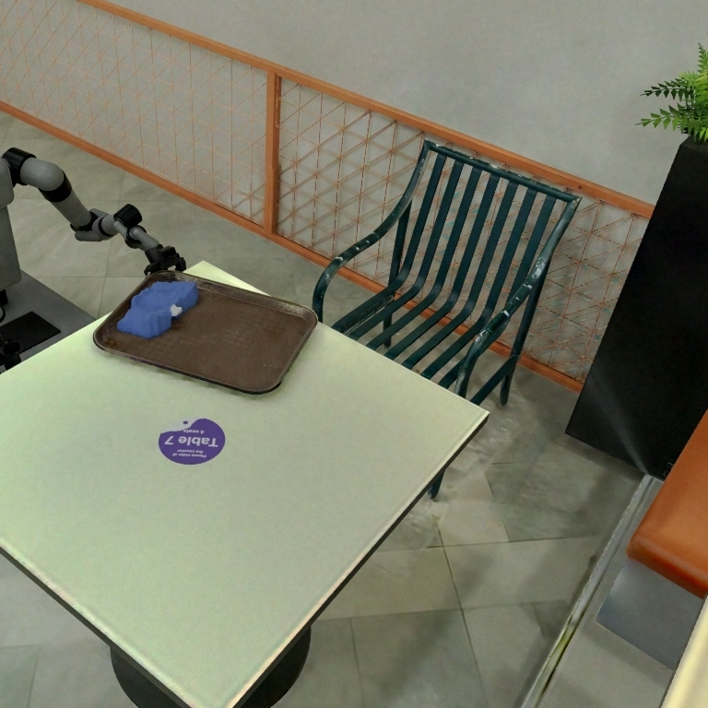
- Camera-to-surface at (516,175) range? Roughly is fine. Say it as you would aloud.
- Two hundred thirty centimetres.
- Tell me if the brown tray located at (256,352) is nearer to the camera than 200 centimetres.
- Yes.
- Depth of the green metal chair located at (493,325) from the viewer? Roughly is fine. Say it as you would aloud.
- Two hundred eight centimetres.
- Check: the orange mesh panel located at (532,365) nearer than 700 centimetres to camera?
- Yes.
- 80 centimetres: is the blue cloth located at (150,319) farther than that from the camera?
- Yes.
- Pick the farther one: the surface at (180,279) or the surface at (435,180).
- The surface at (435,180).
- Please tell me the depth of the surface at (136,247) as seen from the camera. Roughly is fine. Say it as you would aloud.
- Two hundred twenty-nine centimetres.
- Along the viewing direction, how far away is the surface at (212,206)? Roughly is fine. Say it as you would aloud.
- Three hundred fifty-one centimetres.
